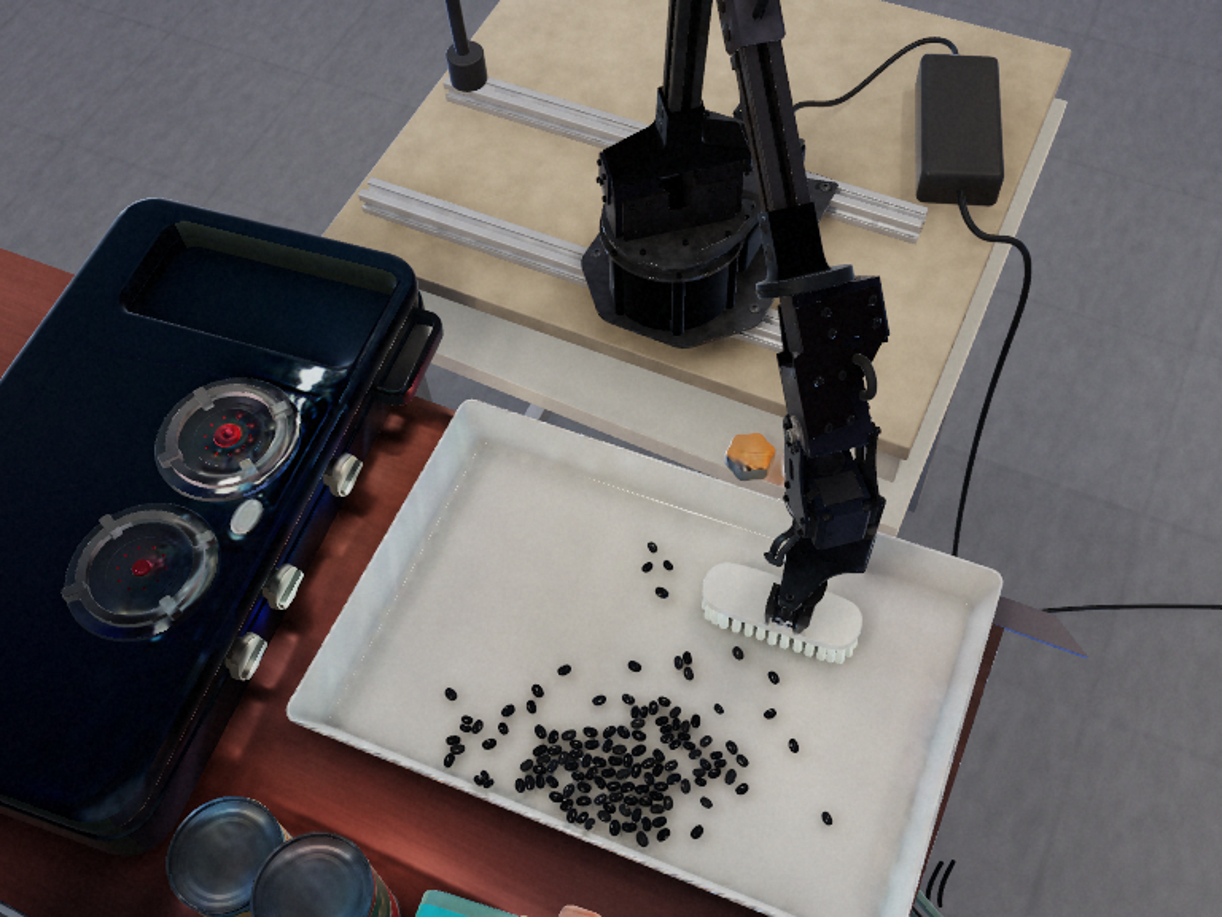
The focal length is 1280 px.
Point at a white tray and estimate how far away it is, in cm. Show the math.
Position in the image: (459, 558)
Endpoints: (363, 573), (951, 765)
Size in pixels = sqrt((951 - 363)^2 + (765 - 573)^2) = 619 px
Physical size: about 38.8 cm
Distance = focal length * physical size / size in pixels = 1280 * 38.8 / 619 = 80.2 cm
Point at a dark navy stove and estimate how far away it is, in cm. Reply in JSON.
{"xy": [179, 545], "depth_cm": 80.5}
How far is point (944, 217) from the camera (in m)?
1.01
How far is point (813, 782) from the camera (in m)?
0.77
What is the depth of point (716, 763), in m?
0.78
